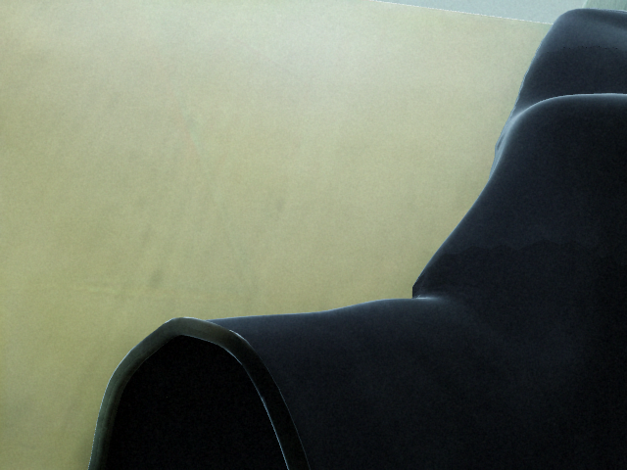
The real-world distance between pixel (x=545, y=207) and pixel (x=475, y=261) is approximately 2.4 centimetres.
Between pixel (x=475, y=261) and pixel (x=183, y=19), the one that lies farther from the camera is pixel (x=183, y=19).
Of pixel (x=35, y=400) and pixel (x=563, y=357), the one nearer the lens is pixel (x=563, y=357).
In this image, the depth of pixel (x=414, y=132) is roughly 29.0 centimetres.
